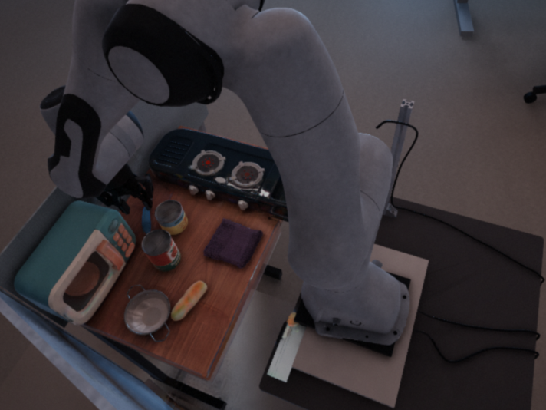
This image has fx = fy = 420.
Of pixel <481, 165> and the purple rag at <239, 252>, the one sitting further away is pixel <481, 165>.
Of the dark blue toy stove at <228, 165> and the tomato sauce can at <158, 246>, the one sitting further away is the dark blue toy stove.
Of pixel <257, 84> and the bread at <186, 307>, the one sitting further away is the bread at <186, 307>.
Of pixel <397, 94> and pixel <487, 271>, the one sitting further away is pixel <397, 94>.
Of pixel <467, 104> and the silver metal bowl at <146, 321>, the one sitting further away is pixel <467, 104>.
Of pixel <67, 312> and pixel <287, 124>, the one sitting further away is pixel <67, 312>.
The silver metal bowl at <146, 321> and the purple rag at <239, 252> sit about 0.25 m from each other.
